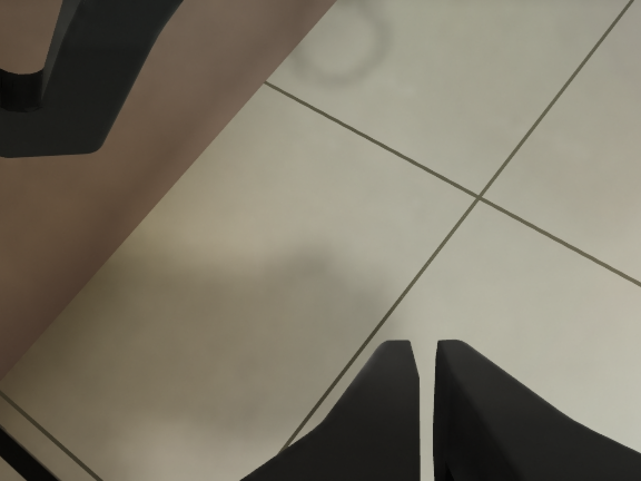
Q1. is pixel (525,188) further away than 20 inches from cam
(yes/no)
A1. Yes.

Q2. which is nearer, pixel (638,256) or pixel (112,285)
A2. Pixel (638,256).

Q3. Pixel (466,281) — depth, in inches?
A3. Roughly 38.5 inches.

